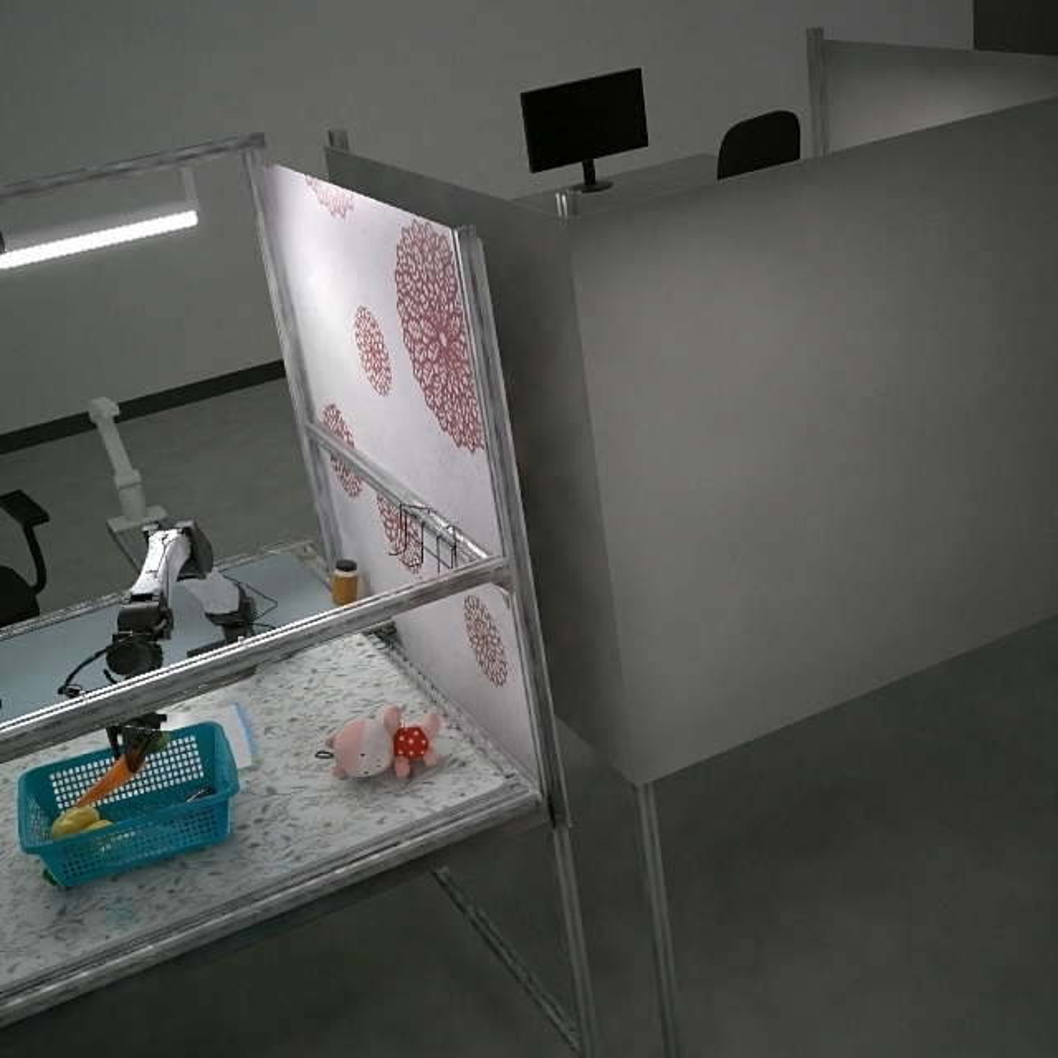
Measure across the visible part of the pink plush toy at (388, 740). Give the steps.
Actual size ≈ 18.3 cm
Opposite edges: (326, 739), (430, 742)
Apparent size = √((430 - 326)² + (742 - 739)²) = 104 px
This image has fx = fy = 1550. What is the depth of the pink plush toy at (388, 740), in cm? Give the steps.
Depth = focal length · actual size / apparent size = 1550 · 18.3 / 104 = 272.7 cm
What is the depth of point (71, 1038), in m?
3.33
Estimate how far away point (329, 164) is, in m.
3.17
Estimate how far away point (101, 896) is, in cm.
248.1
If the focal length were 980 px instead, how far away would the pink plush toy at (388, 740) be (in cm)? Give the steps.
Depth = focal length · actual size / apparent size = 980 · 18.3 / 104 = 172.4 cm
